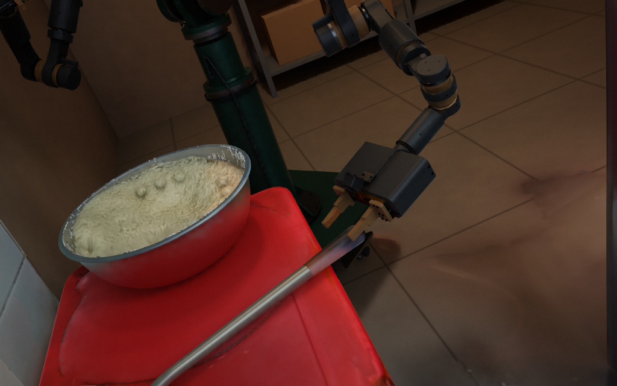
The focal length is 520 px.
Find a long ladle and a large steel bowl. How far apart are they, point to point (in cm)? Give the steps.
Long ladle: at (253, 310), depth ≈ 74.0 cm
Large steel bowl: at (176, 262), depth ≈ 81.7 cm
Gap in the image plane ≈ 14.2 cm
Depth gap = 81.7 − 74.0 = 7.7 cm
Distance = √(gap in the image plane² + depth gap²) = √(14.2² + 7.7²) = 16.2 cm
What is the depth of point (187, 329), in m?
0.787
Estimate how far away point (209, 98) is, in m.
1.328
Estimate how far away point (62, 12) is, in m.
1.401
